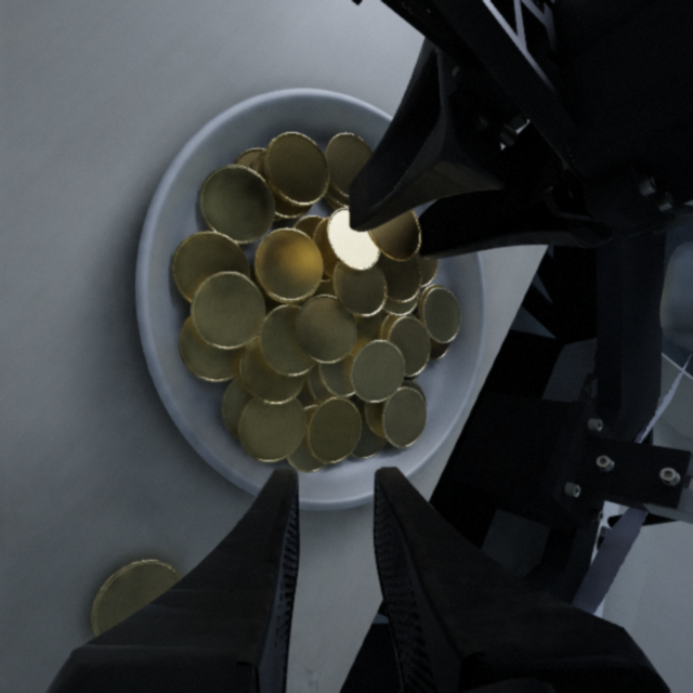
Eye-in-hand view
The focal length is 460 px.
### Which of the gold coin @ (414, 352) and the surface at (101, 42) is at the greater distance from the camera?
the gold coin @ (414, 352)

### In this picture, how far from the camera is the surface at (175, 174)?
17.7 cm

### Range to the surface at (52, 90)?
16.9 cm

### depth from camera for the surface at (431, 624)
6.5 cm

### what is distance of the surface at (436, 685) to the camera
6.2 cm

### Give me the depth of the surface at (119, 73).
18.2 cm

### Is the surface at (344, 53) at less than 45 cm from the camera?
yes

